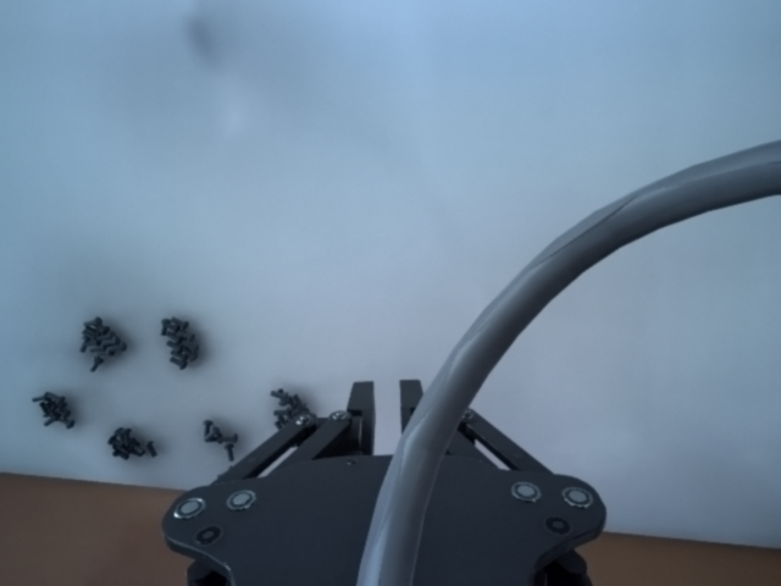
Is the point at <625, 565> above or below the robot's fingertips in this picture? below
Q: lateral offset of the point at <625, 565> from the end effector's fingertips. 4.8 inches to the right
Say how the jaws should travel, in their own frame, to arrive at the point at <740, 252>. 6.3 inches to the right, then 1.6 inches up, then 2.3 inches forward
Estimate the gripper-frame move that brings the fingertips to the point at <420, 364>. 0.6 inches to the right, then 0.8 inches down, then 2.7 inches forward
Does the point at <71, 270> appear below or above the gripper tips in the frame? above
